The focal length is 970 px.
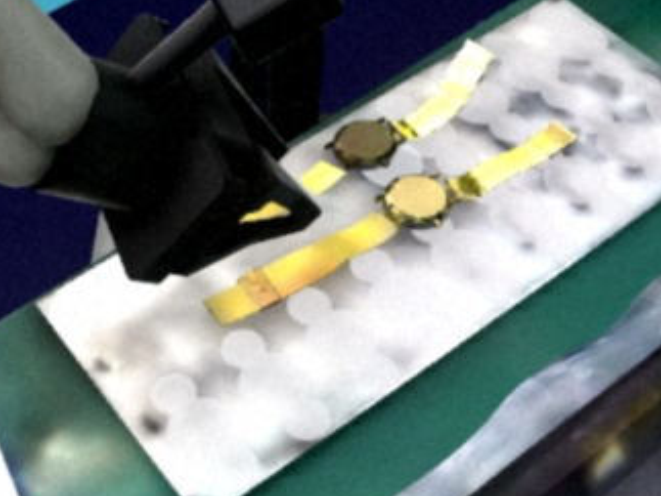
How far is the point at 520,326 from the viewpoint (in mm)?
538

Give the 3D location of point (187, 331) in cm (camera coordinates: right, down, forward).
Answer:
(-7.8, 4.5, 51.9)

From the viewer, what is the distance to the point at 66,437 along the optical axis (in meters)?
0.483

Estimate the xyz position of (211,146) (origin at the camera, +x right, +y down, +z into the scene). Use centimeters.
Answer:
(-4.6, -3.9, 37.4)

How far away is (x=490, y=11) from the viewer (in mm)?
1793

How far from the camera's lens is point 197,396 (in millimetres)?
495

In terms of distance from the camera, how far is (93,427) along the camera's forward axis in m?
0.487

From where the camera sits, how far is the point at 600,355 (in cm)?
41.8

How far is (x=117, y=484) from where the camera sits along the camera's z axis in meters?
0.470

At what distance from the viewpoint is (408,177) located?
570 mm

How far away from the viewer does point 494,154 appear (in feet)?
1.988
